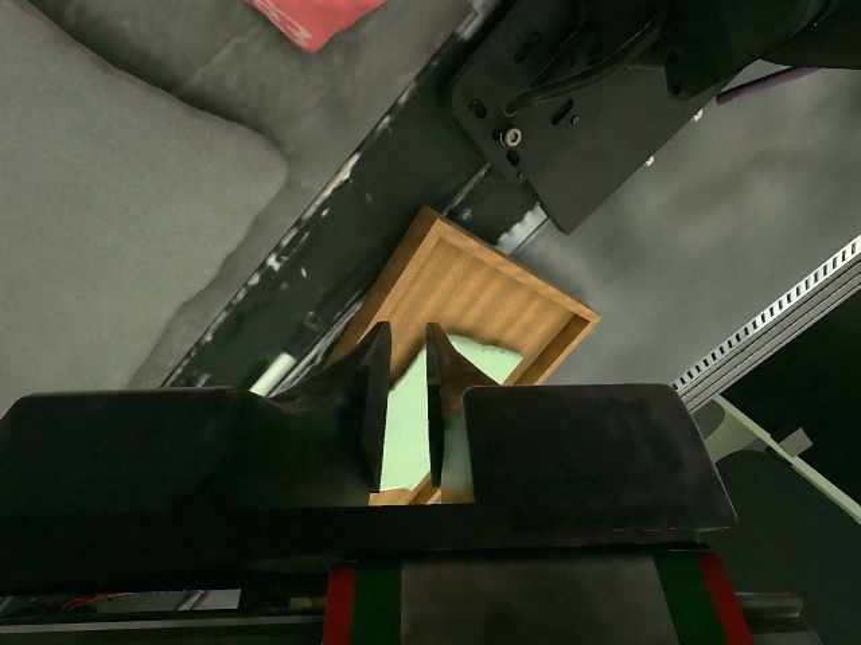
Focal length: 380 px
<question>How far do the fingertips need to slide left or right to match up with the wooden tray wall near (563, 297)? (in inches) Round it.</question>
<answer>4in to the right</answer>
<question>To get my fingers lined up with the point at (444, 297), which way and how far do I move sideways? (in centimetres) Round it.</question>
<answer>2cm to the right</answer>
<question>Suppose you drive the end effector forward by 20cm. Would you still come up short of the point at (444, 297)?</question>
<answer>no</answer>
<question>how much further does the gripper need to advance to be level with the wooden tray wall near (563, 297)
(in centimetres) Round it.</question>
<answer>about 9cm</answer>
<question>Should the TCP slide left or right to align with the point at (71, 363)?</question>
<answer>left</answer>
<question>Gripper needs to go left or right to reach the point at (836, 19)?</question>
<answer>right</answer>
